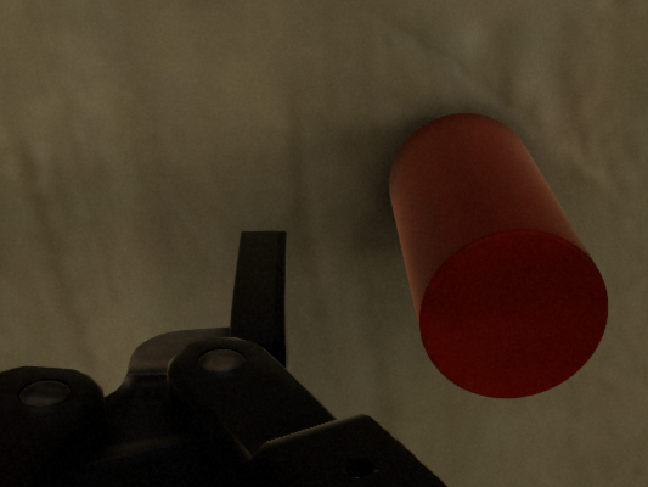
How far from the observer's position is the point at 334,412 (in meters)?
0.245

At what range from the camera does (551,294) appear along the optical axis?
16.7cm

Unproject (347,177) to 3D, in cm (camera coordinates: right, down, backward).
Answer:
(0.5, -1.3, -22.3)

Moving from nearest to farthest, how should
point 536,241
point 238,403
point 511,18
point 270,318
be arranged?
point 238,403 < point 270,318 < point 536,241 < point 511,18

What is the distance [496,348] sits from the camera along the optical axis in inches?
6.73

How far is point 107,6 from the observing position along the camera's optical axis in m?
0.208

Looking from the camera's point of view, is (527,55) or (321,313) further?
(321,313)

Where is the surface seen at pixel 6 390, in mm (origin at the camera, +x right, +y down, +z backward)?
(-33, 15, -116)

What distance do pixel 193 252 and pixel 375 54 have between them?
0.056 meters

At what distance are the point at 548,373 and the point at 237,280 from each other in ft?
0.186

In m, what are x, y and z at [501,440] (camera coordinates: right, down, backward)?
(0.040, 0.045, -0.250)

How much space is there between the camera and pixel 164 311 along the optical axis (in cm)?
23.4

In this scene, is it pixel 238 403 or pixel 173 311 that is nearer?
pixel 238 403

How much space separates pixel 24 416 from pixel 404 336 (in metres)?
0.135

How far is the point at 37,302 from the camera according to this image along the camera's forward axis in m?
0.233

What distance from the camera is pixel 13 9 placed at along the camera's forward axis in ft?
0.682

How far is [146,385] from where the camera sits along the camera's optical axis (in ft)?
0.419

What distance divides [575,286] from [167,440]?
7.5 centimetres

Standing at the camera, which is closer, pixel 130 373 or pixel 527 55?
pixel 130 373

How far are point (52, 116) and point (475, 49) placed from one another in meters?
0.083

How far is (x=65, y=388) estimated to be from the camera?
0.382 feet

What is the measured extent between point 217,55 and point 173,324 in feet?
0.195

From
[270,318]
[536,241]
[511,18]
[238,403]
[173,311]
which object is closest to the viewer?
[238,403]
